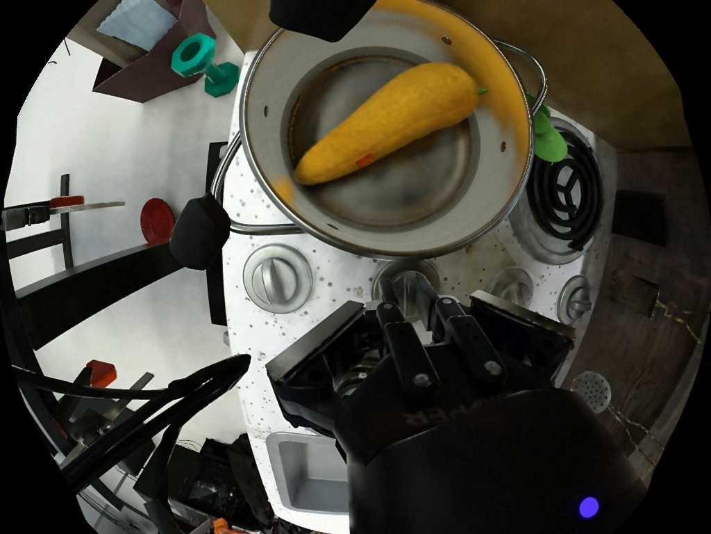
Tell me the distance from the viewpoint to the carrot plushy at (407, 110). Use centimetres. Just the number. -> 10
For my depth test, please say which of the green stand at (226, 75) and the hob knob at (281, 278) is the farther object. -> green stand
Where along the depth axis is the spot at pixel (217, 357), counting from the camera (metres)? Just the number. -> 0.84
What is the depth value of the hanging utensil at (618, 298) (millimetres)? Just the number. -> 131
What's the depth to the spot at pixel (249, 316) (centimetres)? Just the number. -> 19
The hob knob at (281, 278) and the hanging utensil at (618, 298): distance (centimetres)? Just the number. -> 27
